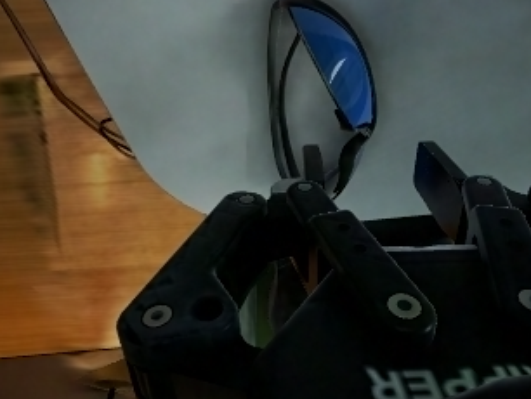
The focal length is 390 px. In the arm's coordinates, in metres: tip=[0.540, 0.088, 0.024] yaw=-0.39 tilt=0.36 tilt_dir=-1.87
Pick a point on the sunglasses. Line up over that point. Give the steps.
Sunglasses: at (339, 73)
Where the gripper would land: (356, 123)
Gap right in the picture ≈ -0.010 m
Gap up in the picture ≈ 0.026 m
Picture right, in the arm's axes = (cos(yaw), sin(yaw)) = (cos(-0.39), sin(-0.39)) = (0.925, -0.380)
Picture up, in the arm's axes = (-sin(yaw), cos(yaw)) = (0.380, 0.925)
Move = gap right × picture right + gap up × picture up = -0.010 × (0.925, -0.380) + 0.026 × (0.380, 0.925) = (0.001, 0.028) m
Goal = tip + move = (0.540, 0.088) + (0.001, 0.028) = (0.541, 0.116) m
Length of the move = √(0.001² + 0.028²) = 0.028 m
Already lined up (within 0.02 m)? 0.028 ≥ 0.02, so no
